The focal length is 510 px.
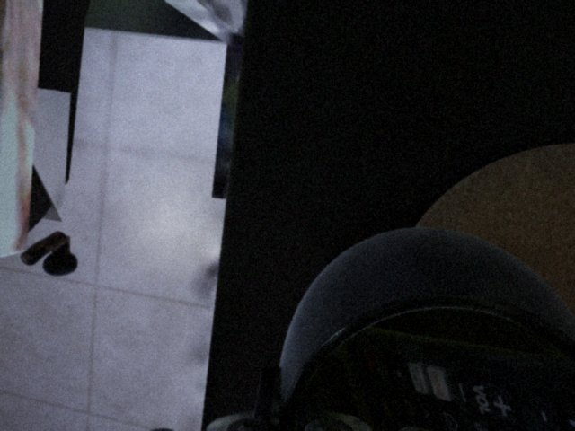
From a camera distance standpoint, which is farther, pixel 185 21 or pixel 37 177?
pixel 185 21

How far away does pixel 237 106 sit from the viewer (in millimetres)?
282

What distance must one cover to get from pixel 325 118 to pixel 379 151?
3.4 centimetres

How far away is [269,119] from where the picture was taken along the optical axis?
27.9cm

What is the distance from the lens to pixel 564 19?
24.4 centimetres

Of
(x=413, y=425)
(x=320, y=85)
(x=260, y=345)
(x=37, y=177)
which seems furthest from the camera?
(x=37, y=177)

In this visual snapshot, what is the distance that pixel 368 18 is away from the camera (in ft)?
0.862

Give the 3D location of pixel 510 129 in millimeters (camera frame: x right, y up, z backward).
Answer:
(111, 43, -254)

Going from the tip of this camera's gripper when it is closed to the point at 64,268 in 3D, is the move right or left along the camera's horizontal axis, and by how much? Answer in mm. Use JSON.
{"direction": "left", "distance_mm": 203}

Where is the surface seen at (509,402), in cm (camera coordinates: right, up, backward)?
(5.4, -4.5, -12.4)

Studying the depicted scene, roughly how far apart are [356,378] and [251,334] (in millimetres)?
101

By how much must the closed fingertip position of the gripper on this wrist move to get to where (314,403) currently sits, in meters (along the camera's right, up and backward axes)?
(0.007, 0.008, 0.027)

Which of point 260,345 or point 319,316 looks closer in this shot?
point 319,316

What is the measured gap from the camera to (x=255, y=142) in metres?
0.282

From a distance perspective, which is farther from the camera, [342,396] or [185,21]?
[185,21]

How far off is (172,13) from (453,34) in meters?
0.787

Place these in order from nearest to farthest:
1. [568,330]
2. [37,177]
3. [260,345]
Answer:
[568,330]
[260,345]
[37,177]

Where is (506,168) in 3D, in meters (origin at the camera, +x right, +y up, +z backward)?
(0.106, 0.023, -0.246)

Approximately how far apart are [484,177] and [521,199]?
0.066 feet

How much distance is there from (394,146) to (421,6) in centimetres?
7.1

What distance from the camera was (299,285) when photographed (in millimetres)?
285

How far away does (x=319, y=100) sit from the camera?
0.272m

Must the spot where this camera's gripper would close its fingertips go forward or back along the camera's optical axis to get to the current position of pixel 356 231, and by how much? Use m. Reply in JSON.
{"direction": "forward", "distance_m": 0.109}

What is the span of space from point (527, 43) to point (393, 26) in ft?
0.214

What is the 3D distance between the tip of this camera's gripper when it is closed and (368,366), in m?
0.036

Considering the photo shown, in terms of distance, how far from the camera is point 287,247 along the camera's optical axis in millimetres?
284

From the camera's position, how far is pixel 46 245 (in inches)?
17.28
